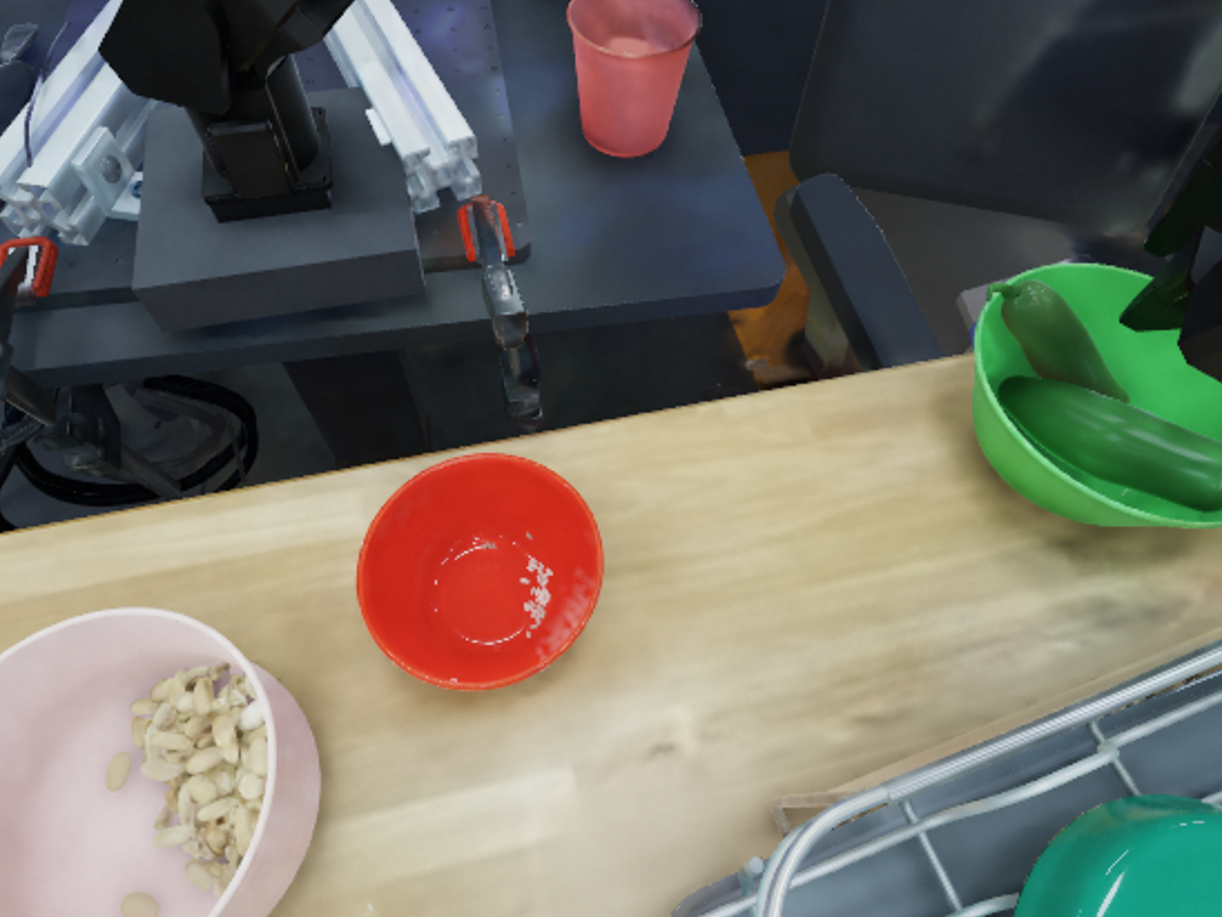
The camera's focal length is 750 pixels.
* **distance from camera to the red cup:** 0.473 m.
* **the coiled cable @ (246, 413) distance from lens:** 0.550 m.
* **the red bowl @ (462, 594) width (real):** 0.110 m.
